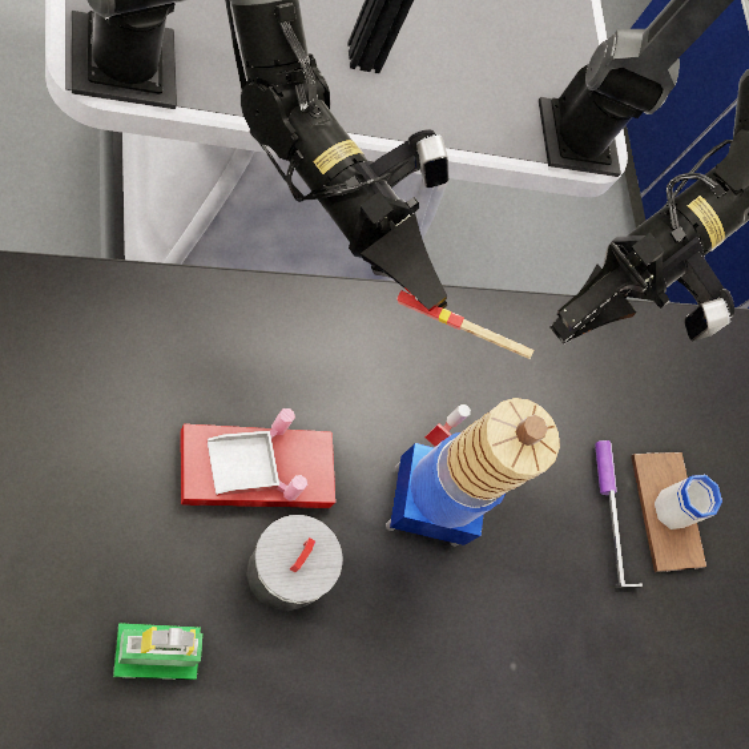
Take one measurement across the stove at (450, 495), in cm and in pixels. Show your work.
Real size ≈ 11.9 cm
Edges: (410, 447), (481, 533)
Apparent size = sqrt((481 - 410)^2 + (533 - 447)^2) = 112 px
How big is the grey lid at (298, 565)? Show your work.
Real size ≈ 8.6 cm
Edges: (298, 514), (298, 601)
Apparent size = 601 - 514 = 87 px
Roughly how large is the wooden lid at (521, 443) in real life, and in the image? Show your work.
Real size ≈ 7.2 cm
Edges: (492, 410), (544, 470)
Apparent size = sqrt((544 - 492)^2 + (470 - 410)^2) = 79 px
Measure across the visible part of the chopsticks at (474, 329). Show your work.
Real size ≈ 13.0 cm
Edges: (397, 295), (531, 354)
Apparent size = sqrt((531 - 397)^2 + (354 - 295)^2) = 146 px
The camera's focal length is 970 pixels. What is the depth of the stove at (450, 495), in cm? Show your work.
Distance from the camera = focal length * real size / apparent size = 970 * 11.9 / 112 = 103.1 cm
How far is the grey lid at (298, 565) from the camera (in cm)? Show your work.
Distance from the camera = focal length * real size / apparent size = 970 * 8.6 / 87 = 95.9 cm
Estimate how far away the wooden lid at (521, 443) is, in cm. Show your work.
Distance from the camera = focal length * real size / apparent size = 970 * 7.2 / 79 = 88.4 cm
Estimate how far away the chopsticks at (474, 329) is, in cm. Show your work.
Distance from the camera = focal length * real size / apparent size = 970 * 13.0 / 146 = 86.4 cm
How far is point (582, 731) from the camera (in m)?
1.083
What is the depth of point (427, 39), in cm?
128.3
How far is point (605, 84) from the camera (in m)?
1.199
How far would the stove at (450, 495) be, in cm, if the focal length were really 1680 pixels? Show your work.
Distance from the camera = focal length * real size / apparent size = 1680 * 11.9 / 112 = 178.5 cm
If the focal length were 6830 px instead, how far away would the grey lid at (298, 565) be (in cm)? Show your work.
Distance from the camera = focal length * real size / apparent size = 6830 * 8.6 / 87 = 675.1 cm
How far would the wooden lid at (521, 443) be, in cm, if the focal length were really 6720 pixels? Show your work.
Distance from the camera = focal length * real size / apparent size = 6720 * 7.2 / 79 = 612.5 cm
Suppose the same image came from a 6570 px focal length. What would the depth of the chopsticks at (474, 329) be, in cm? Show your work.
Distance from the camera = focal length * real size / apparent size = 6570 * 13.0 / 146 = 585.0 cm
